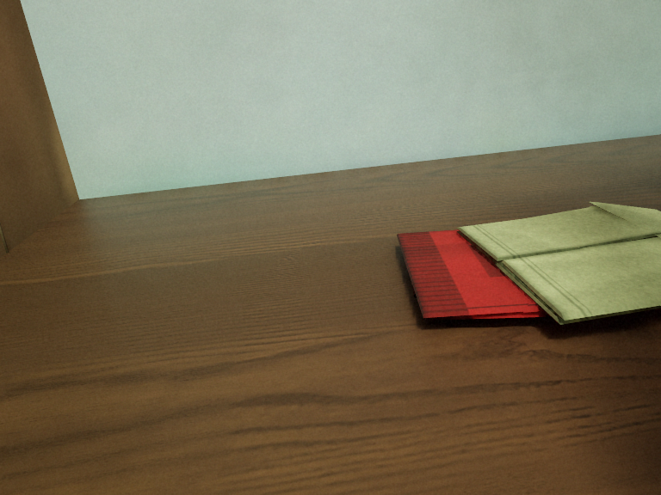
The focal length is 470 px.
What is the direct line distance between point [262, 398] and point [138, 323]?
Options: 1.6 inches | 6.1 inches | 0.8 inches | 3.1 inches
6.1 inches
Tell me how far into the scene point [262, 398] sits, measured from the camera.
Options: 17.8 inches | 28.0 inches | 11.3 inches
11.3 inches
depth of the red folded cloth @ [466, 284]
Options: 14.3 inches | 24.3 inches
14.3 inches
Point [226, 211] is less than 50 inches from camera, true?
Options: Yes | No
Yes
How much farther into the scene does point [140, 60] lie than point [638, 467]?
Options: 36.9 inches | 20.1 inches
20.1 inches
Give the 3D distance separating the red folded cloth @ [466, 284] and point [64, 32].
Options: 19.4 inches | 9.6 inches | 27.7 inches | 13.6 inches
27.7 inches
